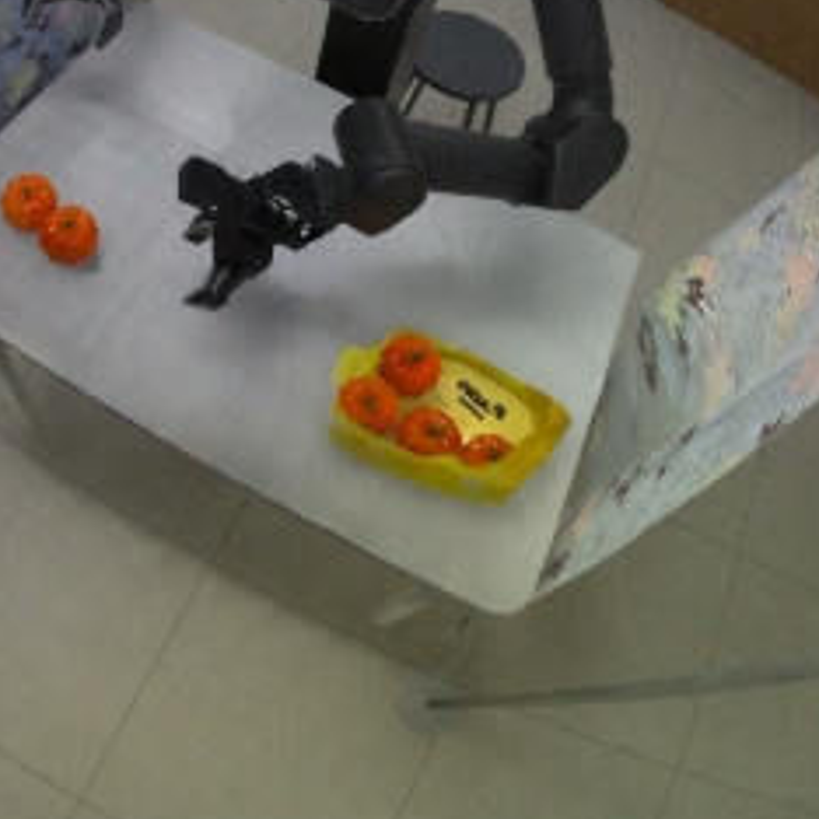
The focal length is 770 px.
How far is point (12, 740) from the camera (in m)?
1.264
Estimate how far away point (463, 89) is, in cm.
177.1
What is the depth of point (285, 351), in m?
1.034
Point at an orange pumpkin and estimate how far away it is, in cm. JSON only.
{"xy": [428, 425], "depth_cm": 96.8}
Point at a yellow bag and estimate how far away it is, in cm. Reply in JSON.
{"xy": [481, 390], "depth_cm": 107.4}
